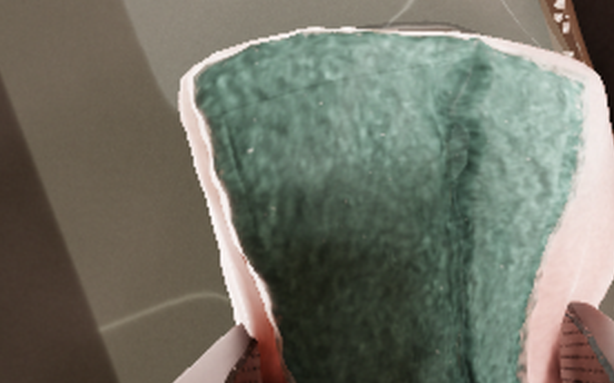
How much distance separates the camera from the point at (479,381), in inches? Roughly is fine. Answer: 3 inches.
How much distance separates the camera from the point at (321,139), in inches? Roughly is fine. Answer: 3 inches.
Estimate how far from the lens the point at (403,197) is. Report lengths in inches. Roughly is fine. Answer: 3 inches.
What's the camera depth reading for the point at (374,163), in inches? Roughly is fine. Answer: 3 inches.
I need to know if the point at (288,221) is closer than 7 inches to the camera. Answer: Yes.
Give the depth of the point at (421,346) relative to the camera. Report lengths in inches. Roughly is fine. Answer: 3 inches.
